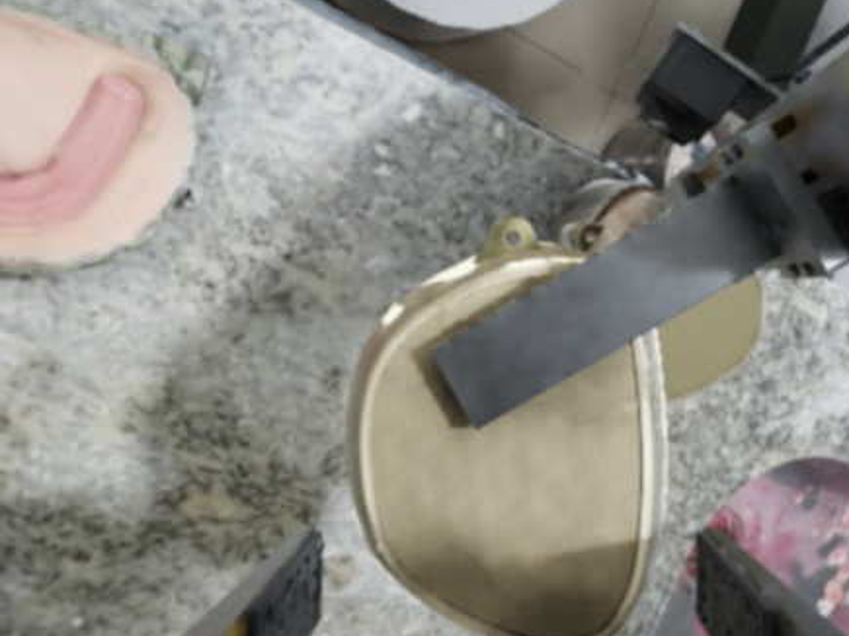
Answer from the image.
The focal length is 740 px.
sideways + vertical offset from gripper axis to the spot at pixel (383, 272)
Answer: left: 5.8 centimeters, up: 8.6 centimeters
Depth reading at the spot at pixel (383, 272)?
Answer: 35.3 centimeters
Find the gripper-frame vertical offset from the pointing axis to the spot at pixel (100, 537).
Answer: down: 3.2 centimeters
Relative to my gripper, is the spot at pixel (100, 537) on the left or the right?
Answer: left
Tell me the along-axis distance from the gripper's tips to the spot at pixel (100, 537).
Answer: 13.8 centimeters
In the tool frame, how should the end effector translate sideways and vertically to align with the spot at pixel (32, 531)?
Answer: left: 20.2 centimeters, down: 2.6 centimeters
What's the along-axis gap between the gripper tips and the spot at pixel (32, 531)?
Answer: 12.6 centimeters
